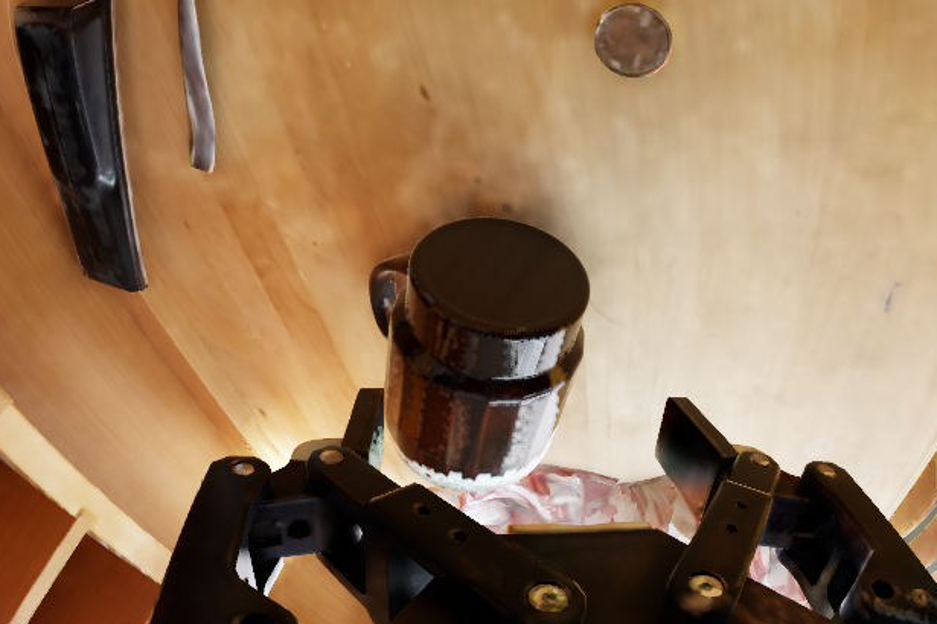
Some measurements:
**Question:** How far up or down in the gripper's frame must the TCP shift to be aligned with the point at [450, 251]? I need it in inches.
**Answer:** Shift 1.7 in up.

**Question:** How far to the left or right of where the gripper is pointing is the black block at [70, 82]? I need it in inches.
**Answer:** I'd say 7.6 in left.

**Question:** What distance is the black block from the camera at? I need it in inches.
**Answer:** Depth: 7.5 in.

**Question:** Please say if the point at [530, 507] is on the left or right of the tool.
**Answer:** Right.

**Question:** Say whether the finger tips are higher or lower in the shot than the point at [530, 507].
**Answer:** The finger tips are higher in the shot.

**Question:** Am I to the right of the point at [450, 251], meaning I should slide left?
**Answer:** Yes.

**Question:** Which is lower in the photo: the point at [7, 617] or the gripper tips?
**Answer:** In the photo, the point at [7, 617] appears lower than the gripper tips.

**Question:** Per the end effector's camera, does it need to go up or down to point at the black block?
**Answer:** I'd say up.

